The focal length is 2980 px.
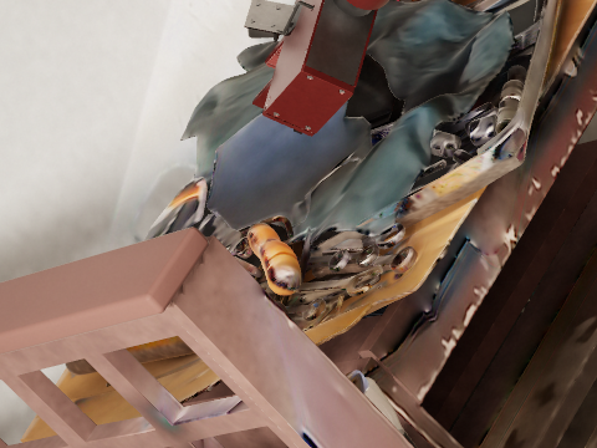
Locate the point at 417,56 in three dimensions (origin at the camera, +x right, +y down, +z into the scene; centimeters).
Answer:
(11.6, -16.3, 290.5)

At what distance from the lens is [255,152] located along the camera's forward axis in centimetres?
286.3

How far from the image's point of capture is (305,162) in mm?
2831

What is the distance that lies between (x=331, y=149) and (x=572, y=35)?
252 millimetres

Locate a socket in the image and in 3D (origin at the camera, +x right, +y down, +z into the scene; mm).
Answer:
(488, 123), at (171, -91, 2693)

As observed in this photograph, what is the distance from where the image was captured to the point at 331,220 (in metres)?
2.74

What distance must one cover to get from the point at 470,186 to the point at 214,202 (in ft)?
0.99

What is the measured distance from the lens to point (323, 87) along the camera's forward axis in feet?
7.27

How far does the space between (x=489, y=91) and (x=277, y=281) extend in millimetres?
283

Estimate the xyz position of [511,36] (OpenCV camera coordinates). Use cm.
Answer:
(20.0, -17.5, 278.7)

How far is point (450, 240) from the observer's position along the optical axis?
8.713 ft

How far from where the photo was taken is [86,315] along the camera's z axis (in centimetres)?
236.9

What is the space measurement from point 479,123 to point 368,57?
32.6 centimetres

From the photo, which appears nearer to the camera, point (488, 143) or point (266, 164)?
point (488, 143)

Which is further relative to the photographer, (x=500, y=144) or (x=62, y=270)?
(x=500, y=144)

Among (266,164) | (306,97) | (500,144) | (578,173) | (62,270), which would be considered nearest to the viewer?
(306,97)

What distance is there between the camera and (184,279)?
2328 millimetres

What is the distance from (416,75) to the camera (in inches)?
113.56

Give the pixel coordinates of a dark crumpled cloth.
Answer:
(445,50)
